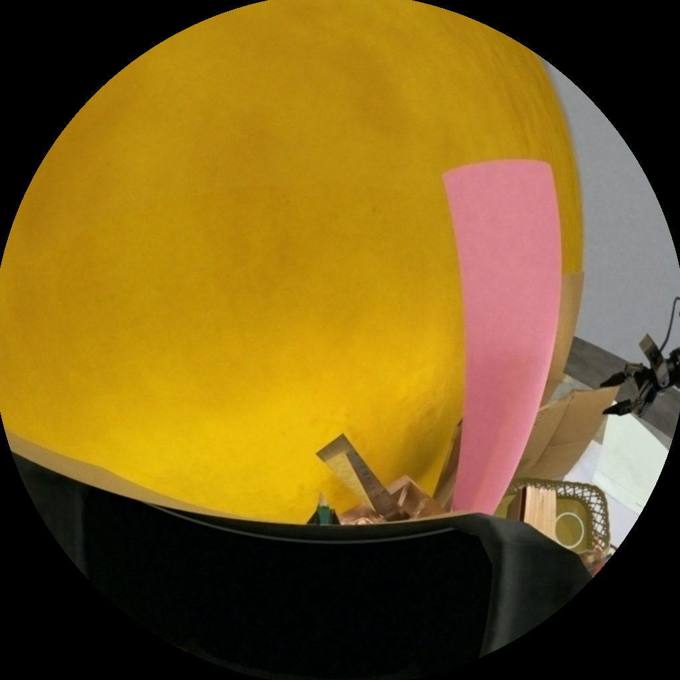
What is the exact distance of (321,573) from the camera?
0.011 meters

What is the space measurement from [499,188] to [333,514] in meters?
0.169

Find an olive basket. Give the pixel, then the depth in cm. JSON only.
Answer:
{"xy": [559, 498], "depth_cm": 26.4}

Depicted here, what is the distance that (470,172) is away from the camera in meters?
0.073

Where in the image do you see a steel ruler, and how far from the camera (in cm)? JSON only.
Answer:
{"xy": [341, 462], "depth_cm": 16.8}

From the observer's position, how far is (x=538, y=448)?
1.253 ft

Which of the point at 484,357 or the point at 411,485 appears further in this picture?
the point at 411,485

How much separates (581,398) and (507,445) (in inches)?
18.39

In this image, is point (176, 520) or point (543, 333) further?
point (543, 333)

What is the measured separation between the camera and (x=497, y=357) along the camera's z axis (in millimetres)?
106

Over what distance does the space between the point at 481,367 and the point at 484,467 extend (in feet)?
0.312

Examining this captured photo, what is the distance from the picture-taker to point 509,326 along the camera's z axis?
0.308 ft

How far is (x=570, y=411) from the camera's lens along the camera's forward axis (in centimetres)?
34.2

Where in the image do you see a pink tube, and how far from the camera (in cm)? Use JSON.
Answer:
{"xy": [499, 261], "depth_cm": 8.4}

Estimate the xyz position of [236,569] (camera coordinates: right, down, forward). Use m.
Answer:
(-0.007, 0.016, 0.010)

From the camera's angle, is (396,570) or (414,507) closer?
(396,570)

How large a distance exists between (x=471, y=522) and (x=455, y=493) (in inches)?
10.90

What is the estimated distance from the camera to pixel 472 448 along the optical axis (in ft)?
0.491

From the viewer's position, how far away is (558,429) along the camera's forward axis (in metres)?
0.366

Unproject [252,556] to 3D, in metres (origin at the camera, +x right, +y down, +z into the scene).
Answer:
(-0.006, 0.015, 0.011)
